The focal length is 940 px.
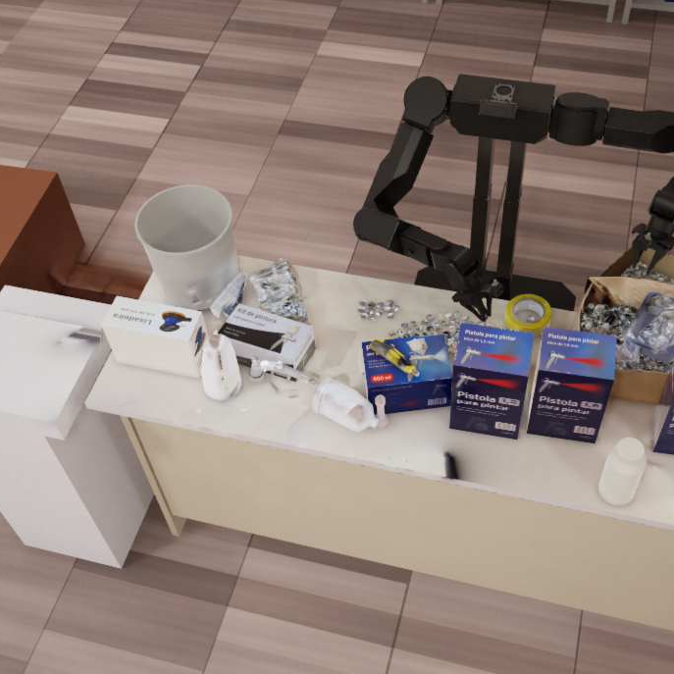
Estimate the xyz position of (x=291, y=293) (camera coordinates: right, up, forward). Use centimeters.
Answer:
(-12.6, 12.0, 262.7)

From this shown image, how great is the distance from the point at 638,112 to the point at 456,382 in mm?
874

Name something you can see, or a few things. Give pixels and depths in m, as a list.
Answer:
- white plastic paint cup (342, 411): 2.344 m
- yellow tape roll (514, 320): 2.530 m
- grey bucket (168, 226): 2.701 m
- dark blue box (501, 375): 2.151 m
- white sander carton (164, 340): 2.426 m

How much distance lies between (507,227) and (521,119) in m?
0.545

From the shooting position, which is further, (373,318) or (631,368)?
(373,318)

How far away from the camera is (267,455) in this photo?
8.796ft

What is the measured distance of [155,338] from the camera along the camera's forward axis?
2.430 m

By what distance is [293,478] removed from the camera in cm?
274.6

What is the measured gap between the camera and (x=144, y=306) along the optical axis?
2.474 m

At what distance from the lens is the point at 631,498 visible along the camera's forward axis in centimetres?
221.4

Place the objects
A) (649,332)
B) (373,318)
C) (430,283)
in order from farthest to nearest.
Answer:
(430,283) → (373,318) → (649,332)

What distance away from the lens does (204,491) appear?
9.783ft

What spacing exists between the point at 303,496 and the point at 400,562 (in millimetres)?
425

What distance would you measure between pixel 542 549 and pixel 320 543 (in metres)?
0.741

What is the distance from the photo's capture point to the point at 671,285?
8.006ft

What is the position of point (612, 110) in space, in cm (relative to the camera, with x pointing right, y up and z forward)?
(71.5, 58.8, 243.7)

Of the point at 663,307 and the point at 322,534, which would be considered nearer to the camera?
the point at 663,307

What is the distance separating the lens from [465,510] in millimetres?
2617
